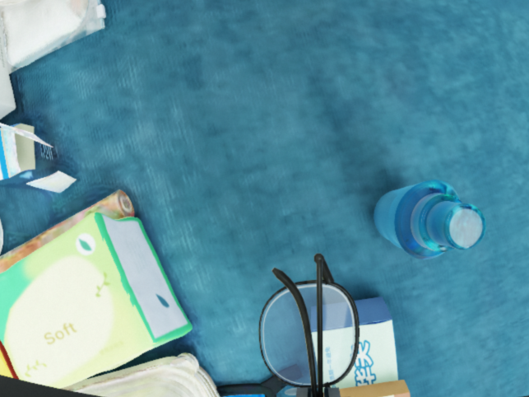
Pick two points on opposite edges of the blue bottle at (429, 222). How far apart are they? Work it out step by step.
Actual span ≈ 3.9 cm
Endpoints: (420, 182), (438, 256)
Span in pixels = √((438 - 420)² + (256 - 182)²) = 76 px
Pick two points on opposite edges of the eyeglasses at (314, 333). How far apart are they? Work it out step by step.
Actual span ≈ 4.6 cm
Endpoints: (258, 333), (359, 333)
Span in pixels = 359 - 258 = 101 px
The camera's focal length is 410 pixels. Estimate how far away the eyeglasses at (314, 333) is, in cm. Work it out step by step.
Depth = focal length · actual span / span in pixels = 410 · 4.6 / 101 = 18.7 cm
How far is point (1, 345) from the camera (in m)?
0.248
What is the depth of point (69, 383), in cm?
24.3
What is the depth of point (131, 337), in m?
0.240
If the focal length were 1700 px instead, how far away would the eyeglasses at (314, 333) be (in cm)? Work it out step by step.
Depth = focal length · actual span / span in pixels = 1700 · 4.6 / 101 = 77.4 cm
